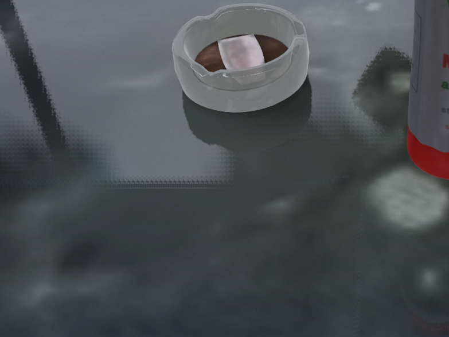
Tell me the width of the small round dish at (289, 62) in the real world.
[1] 21.8cm
[2] 10.2cm
Answer: [2] 10.2cm
Say the depth of the small round dish at (289, 62).
[1] 53.3cm
[2] 115.5cm
Answer: [1] 53.3cm
